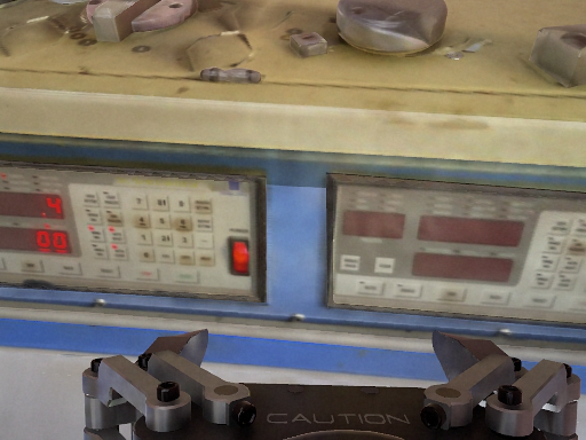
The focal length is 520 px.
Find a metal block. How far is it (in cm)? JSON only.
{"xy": [316, 42], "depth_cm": 32.7}
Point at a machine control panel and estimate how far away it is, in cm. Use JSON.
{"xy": [523, 277], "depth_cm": 33.5}
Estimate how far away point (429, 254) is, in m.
0.33
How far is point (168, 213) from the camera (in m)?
0.34
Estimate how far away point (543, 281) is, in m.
0.34
